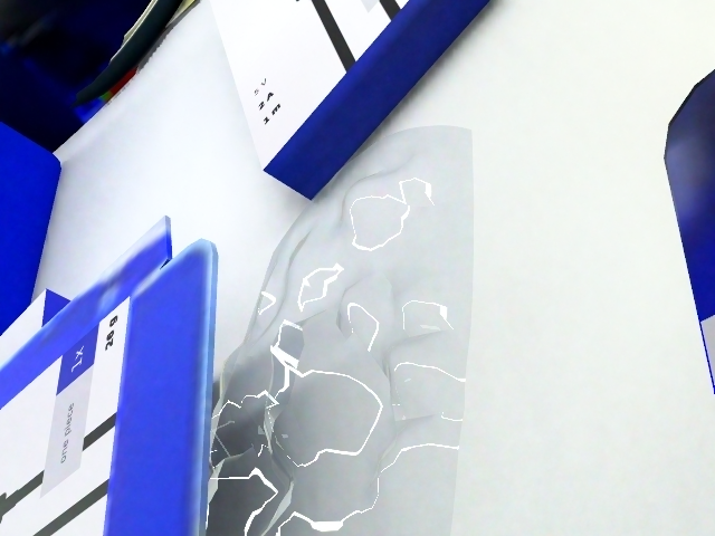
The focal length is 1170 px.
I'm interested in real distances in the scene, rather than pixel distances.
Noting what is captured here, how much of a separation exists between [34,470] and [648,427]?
0.565 feet

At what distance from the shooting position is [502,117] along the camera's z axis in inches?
11.94

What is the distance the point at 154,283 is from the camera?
1.021ft

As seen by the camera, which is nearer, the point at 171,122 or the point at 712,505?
the point at 712,505

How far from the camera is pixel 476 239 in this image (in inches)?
11.34

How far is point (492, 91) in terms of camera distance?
0.312m

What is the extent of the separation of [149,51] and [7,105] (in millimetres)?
80

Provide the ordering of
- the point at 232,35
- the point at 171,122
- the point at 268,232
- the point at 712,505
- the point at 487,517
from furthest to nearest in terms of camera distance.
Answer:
the point at 171,122 → the point at 232,35 → the point at 268,232 → the point at 487,517 → the point at 712,505

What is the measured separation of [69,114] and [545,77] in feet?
1.082

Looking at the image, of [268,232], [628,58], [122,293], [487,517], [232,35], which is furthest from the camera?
[232,35]

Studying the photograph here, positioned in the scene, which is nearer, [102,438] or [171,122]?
[102,438]

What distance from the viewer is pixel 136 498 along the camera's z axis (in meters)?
0.265

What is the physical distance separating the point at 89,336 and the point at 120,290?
0.016m

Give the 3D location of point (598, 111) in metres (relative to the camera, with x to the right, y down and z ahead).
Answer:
(0.057, -0.037, 0.275)

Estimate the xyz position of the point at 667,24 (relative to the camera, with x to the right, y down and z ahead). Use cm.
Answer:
(7.2, -5.7, 27.0)

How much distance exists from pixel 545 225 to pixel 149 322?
0.347ft

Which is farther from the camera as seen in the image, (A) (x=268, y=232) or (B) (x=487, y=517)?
(A) (x=268, y=232)

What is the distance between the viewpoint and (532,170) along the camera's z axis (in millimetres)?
284

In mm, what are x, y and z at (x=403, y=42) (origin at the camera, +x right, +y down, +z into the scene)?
(13, -65, 335)

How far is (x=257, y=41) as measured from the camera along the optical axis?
0.397 meters

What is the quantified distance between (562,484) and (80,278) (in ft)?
0.965

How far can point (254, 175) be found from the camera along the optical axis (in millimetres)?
399

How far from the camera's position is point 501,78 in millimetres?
312
